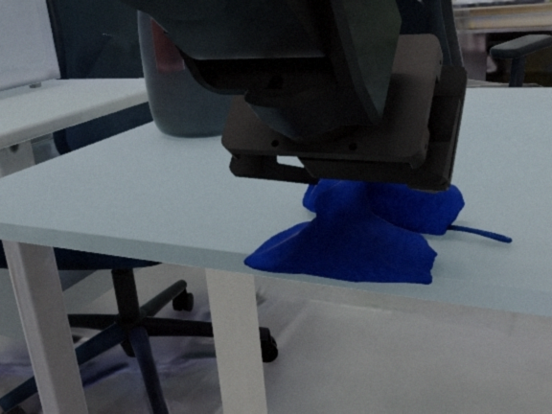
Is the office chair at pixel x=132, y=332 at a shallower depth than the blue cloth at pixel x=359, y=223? No
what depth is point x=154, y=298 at Somewhere near 1691 mm.
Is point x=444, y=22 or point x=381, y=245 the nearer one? Going with point x=381, y=245.
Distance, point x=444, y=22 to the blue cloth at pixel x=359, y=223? Approximately 1635 mm.
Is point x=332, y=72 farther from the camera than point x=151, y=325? No
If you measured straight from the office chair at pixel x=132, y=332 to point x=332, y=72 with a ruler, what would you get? Just about 1359 mm.
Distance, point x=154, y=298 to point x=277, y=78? My estimate is 1490 mm.
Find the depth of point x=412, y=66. 300 mm or so.
